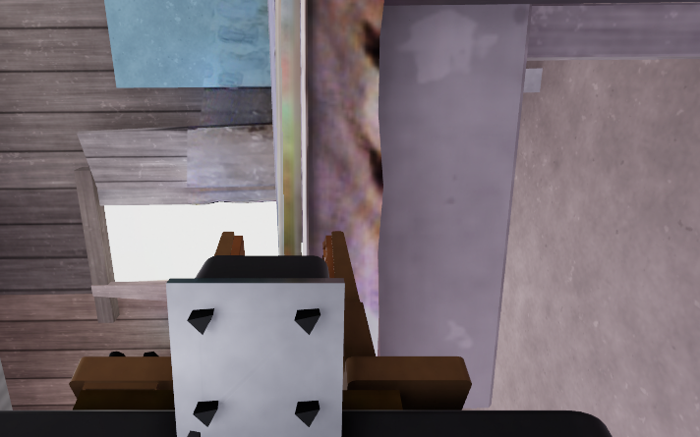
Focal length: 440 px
Query: Distance from camera to point (448,246) minus distance to point (320,324): what is it?
Result: 20.1 centimeters
Query: Depth of point (194,377) from the viewer?
Result: 6.9 centimeters
Query: From where this photo was taken, how far away is point (478,395)?
Result: 30.0 centimeters
Query: between point (232,353) and point (560,427) which is further from camera
Result: point (560,427)
Query: what is distance of point (185,305) to the camera
Result: 6.6 centimeters
Query: Between point (232,353) and point (448,246), what's the distance?
Result: 21.6 centimeters
